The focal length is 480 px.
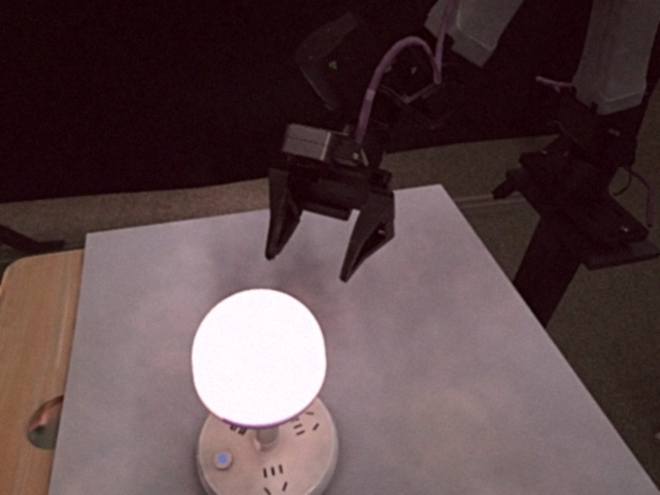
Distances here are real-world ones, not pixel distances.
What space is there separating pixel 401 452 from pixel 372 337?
0.411ft

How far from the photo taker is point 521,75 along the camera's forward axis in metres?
1.835

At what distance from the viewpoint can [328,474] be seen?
0.393m

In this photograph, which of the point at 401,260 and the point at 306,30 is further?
the point at 306,30

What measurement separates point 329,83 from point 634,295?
1.354 m

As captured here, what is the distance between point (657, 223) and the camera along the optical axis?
165.7 cm

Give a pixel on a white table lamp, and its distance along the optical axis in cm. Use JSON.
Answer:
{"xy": [260, 370], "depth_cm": 27.7}

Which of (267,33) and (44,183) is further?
(44,183)

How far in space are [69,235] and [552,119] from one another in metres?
1.882

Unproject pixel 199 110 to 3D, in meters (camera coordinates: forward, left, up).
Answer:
(1.526, 0.414, 0.433)

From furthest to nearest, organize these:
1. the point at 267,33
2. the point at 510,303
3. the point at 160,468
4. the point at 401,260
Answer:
the point at 267,33, the point at 401,260, the point at 510,303, the point at 160,468

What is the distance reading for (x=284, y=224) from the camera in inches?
18.66

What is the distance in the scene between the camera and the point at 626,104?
1.726ft

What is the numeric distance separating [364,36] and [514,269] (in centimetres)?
120.5

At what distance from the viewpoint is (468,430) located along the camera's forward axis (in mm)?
448

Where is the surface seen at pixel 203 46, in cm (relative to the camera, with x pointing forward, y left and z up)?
(139.8, 36.7, 58.3)

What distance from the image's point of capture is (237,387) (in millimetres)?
278

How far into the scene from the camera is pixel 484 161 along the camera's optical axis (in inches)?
75.07
